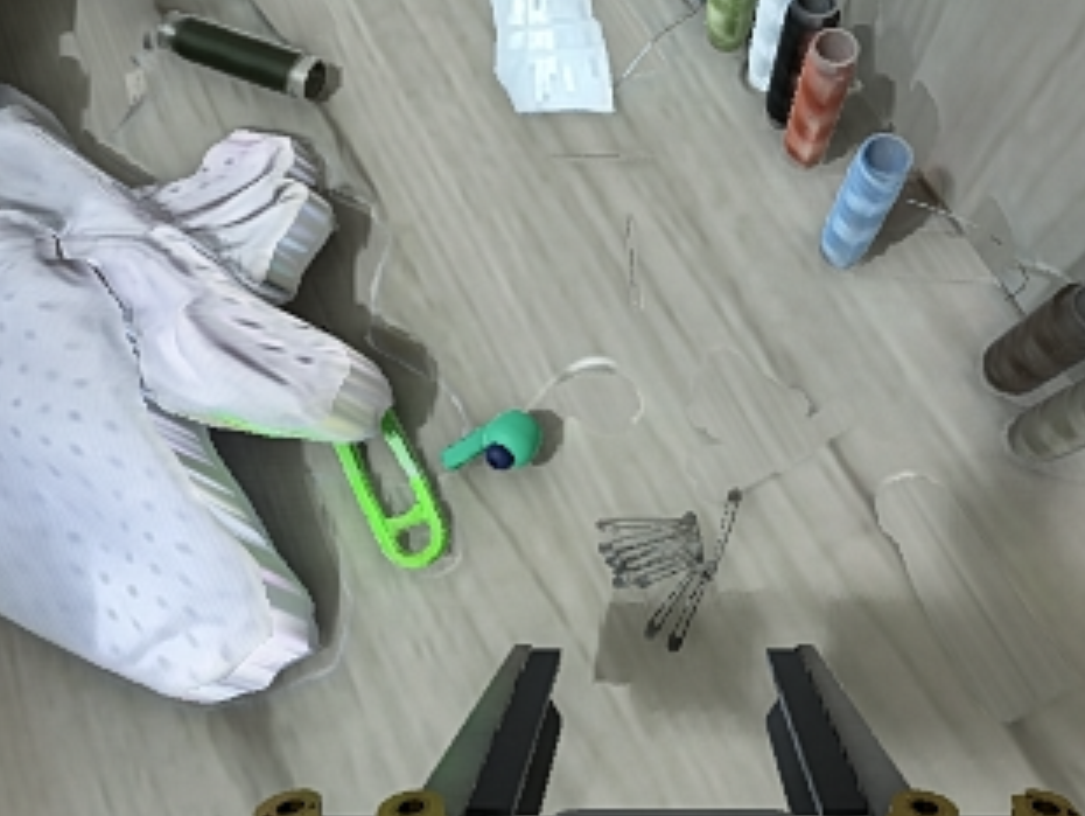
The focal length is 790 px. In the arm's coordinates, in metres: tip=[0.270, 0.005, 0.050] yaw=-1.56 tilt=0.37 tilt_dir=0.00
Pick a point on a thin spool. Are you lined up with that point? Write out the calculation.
Thin spool: at (1037, 443)
Where the gripper would land: (662, 676)
Gap right in the picture ≈ 0.111 m
Gap up in the picture ≈ 0.066 m
Picture right, in the arm's axes = (cos(yaw), sin(yaw)) = (cos(-1.56), sin(-1.56)) = (0.011, -1.000)
Picture up, in the arm's axes = (-sin(yaw), cos(yaw)) = (1.000, 0.011)
Move = gap right × picture right + gap up × picture up = 0.111 × (0.011, -1.000) + 0.066 × (1.000, 0.011) = (0.067, -0.110) m
Target = tip + move = (0.270, 0.005) + (0.067, -0.110) = (0.337, -0.105) m
Distance to move = √(0.067² + (-0.110)²) = 0.129 m
Lined up (within 0.02 m)? 0.129 ≥ 0.02, so no
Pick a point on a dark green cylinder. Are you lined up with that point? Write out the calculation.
Dark green cylinder: at (288, 68)
Where the gripper would land: (662, 676)
Gap right in the picture ≈ -0.135 m
Gap up in the picture ≈ 0.203 m
Picture right, in the arm's axes = (cos(yaw), sin(yaw)) = (cos(-1.56), sin(-1.56)) = (0.011, -1.000)
Picture up, in the arm's axes = (-sin(yaw), cos(yaw)) = (1.000, 0.011)
Move = gap right × picture right + gap up × picture up = -0.135 × (0.011, -1.000) + 0.203 × (1.000, 0.011) = (0.202, 0.137) m
Target = tip + move = (0.270, 0.005) + (0.202, 0.137) = (0.472, 0.142) m
Distance to move = √(0.202² + 0.137²) = 0.244 m
Lined up (within 0.02 m)? 0.244 ≥ 0.02, so no
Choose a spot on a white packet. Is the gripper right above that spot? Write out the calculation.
White packet: at (540, 12)
Where the gripper would land: (662, 676)
Gap right in the picture ≈ -0.047 m
Gap up in the picture ≈ 0.239 m
Picture right, in the arm's axes = (cos(yaw), sin(yaw)) = (cos(-1.56), sin(-1.56)) = (0.011, -1.000)
Picture up, in the arm's axes = (-sin(yaw), cos(yaw)) = (1.000, 0.011)
Move = gap right × picture right + gap up × picture up = -0.047 × (0.011, -1.000) + 0.239 × (1.000, 0.011) = (0.238, 0.050) m
Target = tip + move = (0.270, 0.005) + (0.238, 0.050) = (0.508, 0.055) m
Distance to move = √(0.238² + 0.050²) = 0.243 m
Lined up (within 0.02 m)? 0.243 ≥ 0.02, so no
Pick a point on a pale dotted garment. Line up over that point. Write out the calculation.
Pale dotted garment: at (96, 383)
Where the gripper would land: (662, 676)
Gap right in the picture ≈ -0.153 m
Gap up in the picture ≈ 0.075 m
Picture right, in the arm's axes = (cos(yaw), sin(yaw)) = (cos(-1.56), sin(-1.56)) = (0.011, -1.000)
Picture up, in the arm's axes = (-sin(yaw), cos(yaw)) = (1.000, 0.011)
Move = gap right × picture right + gap up × picture up = -0.153 × (0.011, -1.000) + 0.075 × (1.000, 0.011) = (0.073, 0.154) m
Target = tip + move = (0.270, 0.005) + (0.073, 0.154) = (0.343, 0.159) m
Distance to move = √(0.073² + 0.154²) = 0.170 m
Lined up before moving (within 0.02 m)? 0.170 ≥ 0.02, so no
